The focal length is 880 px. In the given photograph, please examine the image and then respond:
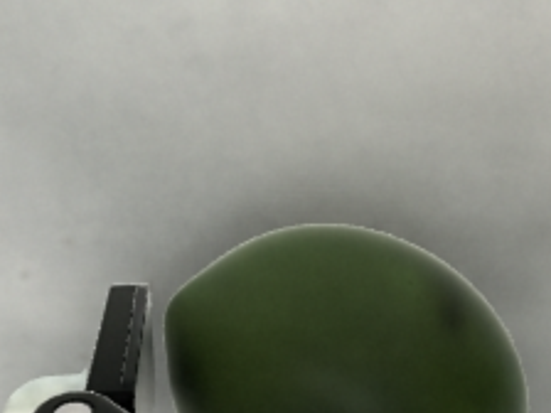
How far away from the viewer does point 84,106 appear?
0.168 m

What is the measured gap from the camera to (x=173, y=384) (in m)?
0.157

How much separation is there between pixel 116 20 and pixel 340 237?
0.188 feet

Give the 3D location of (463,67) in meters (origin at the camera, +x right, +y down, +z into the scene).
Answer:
(0.035, -0.027, 0.172)

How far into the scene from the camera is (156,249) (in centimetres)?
18.4

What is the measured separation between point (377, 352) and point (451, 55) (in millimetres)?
62

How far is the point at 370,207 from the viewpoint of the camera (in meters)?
0.185

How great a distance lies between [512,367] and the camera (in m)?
0.156

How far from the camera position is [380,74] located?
6.75 inches

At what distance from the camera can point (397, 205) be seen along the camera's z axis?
18.5 centimetres

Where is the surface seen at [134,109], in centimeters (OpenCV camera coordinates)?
(-2.8, -1.9, 17.0)

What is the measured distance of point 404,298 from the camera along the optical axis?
14.7cm

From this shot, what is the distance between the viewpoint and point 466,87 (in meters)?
0.174

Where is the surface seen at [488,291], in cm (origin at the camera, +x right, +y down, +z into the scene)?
(4.5, 1.8, 19.7)
